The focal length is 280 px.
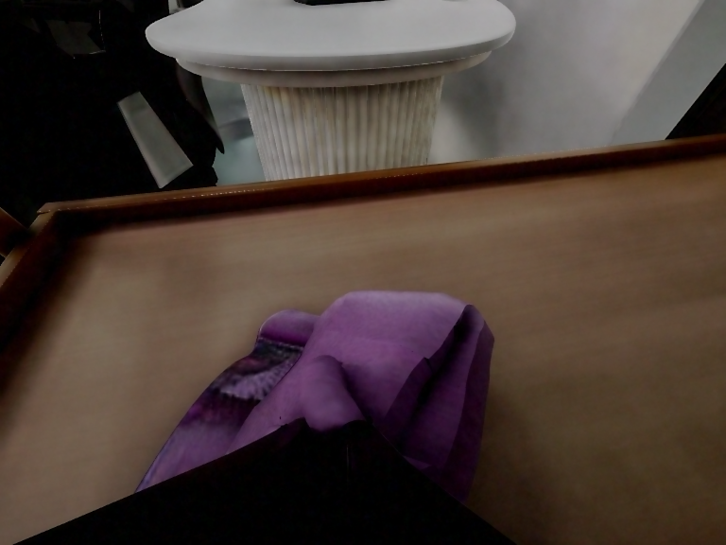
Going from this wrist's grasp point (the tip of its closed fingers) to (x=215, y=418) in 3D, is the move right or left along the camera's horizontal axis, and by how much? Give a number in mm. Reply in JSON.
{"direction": "left", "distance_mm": 49}

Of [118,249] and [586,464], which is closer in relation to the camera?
[586,464]

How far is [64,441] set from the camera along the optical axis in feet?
0.436

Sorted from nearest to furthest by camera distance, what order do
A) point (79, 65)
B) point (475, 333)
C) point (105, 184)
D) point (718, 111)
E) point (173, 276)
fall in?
point (475, 333), point (173, 276), point (718, 111), point (79, 65), point (105, 184)

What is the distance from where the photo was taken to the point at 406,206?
0.784 ft

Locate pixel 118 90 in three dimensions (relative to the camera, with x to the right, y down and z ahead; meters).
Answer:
(-0.423, -0.315, 0.492)

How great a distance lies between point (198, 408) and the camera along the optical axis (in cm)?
10.7

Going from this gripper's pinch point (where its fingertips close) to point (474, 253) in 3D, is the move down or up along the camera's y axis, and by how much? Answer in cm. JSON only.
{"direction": "up", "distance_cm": 5.5}

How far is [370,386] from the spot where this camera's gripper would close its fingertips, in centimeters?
1.5

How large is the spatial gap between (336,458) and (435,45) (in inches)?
12.22

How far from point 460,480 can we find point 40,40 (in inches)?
28.06

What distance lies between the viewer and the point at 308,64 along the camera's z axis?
0.228 m

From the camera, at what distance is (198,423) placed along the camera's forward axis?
10.5 cm

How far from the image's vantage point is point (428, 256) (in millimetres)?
204

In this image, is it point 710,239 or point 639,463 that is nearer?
point 639,463

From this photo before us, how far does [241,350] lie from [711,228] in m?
0.353

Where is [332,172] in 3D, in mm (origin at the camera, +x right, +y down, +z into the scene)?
(-40, -130, 371)

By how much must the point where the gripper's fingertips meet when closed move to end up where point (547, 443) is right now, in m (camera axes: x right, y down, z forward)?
(0.092, 0.038, 0.064)

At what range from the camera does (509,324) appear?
17.0 cm

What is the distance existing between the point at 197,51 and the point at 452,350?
30.4 cm

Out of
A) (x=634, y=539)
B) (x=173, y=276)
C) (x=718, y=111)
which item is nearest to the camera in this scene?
(x=634, y=539)

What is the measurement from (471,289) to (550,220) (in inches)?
4.09

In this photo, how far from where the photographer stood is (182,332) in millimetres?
167

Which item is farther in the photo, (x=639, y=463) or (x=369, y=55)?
(x=369, y=55)

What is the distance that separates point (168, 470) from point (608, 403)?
0.194 metres

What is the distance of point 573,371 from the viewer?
15.2cm

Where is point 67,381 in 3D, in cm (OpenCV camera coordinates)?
(-15.5, 5.7, 15.0)
